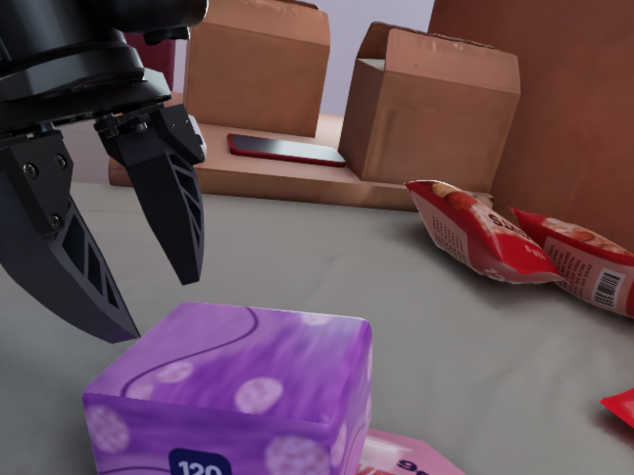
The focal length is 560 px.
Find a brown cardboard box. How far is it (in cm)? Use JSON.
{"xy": [398, 92], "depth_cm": 70.6}
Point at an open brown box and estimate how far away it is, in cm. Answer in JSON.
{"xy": [265, 87], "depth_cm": 85.5}
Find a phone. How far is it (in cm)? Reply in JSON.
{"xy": [305, 155], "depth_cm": 77.7}
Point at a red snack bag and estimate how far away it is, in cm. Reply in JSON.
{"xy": [455, 213], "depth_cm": 61.5}
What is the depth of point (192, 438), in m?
0.237
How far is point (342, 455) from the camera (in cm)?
24.2
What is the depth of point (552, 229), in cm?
62.1
